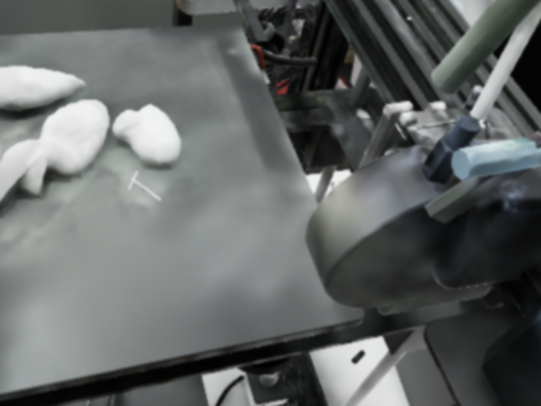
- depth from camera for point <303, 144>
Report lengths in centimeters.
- 45.0 cm
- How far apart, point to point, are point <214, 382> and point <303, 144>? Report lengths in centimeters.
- 35.7 cm
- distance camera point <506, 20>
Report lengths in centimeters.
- 14.0 cm
